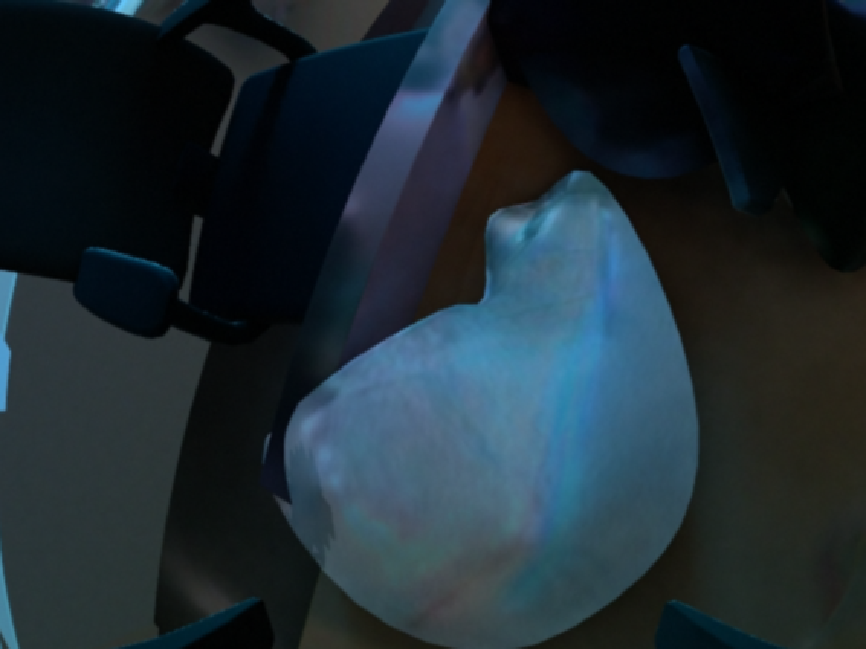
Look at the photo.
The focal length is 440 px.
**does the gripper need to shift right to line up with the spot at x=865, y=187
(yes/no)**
Yes.

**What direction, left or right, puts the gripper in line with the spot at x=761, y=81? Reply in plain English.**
Pretty sure it's right.

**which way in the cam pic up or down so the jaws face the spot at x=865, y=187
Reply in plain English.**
Up.

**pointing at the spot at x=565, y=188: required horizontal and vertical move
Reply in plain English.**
It needs 5.1 cm to the right and 12.7 cm up.

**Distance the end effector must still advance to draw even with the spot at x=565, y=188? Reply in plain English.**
That'd be 15.1 cm.

